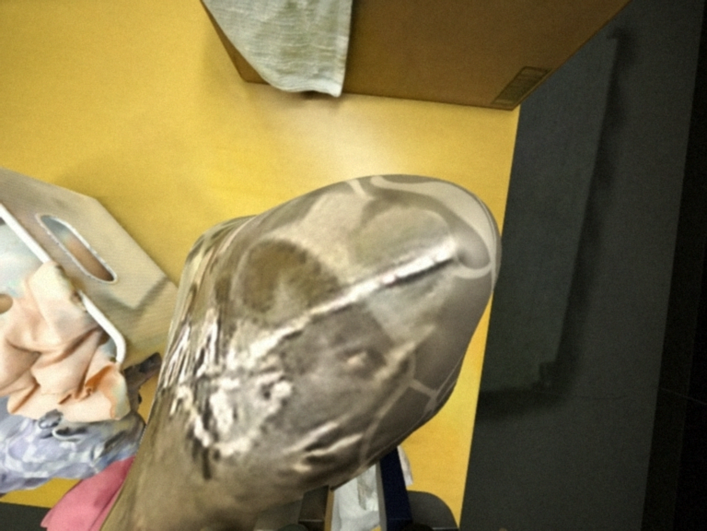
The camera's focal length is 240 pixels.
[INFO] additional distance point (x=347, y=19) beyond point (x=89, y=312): 4.2 centimeters
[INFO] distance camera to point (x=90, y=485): 33.2 centimeters
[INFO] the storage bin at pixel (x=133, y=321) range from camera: 26.8 centimeters
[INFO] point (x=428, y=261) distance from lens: 7.0 centimeters
